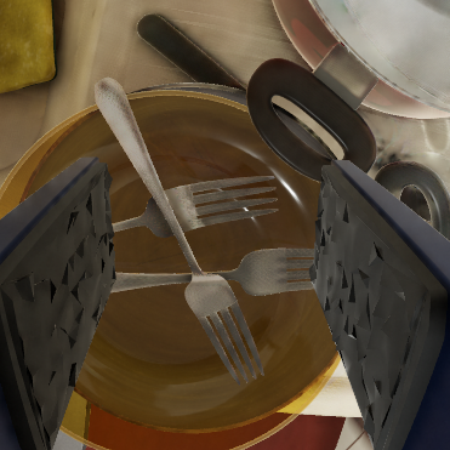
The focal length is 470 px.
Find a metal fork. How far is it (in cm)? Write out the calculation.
Position in the image: (254, 277)
Edge pixels: (258, 249), (258, 295)
Apparent size = 295 − 249 = 46 px
Physical size ≈ 2.6 cm
Distance = focal length × physical size ÷ apparent size = 470 × 2.6 ÷ 46 = 26.6 cm
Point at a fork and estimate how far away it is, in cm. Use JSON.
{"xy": [125, 127], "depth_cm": 23.6}
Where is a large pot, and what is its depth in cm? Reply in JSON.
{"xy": [366, 6], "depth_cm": 32.7}
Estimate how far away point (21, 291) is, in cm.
4.5
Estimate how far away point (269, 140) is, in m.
0.232
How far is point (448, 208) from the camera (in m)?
0.268
